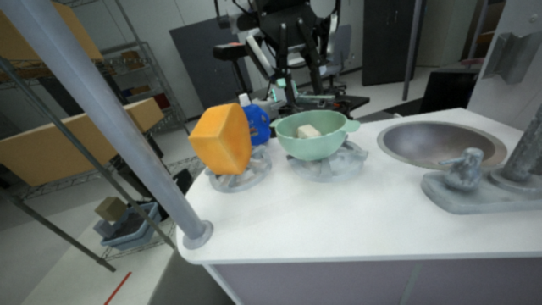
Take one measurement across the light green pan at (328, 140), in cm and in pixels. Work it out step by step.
Physical span ≈ 12.5 cm
Edges: (280, 144), (359, 122)
Apparent span = √((359 - 280)² + (144 - 122)²) = 82 px
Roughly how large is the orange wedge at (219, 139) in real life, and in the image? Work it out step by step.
Physical span ≈ 12.0 cm
Edges: (213, 106), (226, 174)
Apparent span = √((226 - 213)² + (174 - 106)²) = 69 px
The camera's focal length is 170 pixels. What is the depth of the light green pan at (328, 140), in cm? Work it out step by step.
Distance from the camera = focal length × physical span / apparent span = 170 × 12.5 / 82 = 25.9 cm
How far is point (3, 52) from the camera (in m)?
0.764
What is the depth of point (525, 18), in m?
0.252
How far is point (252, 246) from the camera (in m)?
0.215
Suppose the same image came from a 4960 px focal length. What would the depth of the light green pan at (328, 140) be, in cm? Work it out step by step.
Distance from the camera = focal length × physical span / apparent span = 4960 × 12.5 / 82 = 756.1 cm
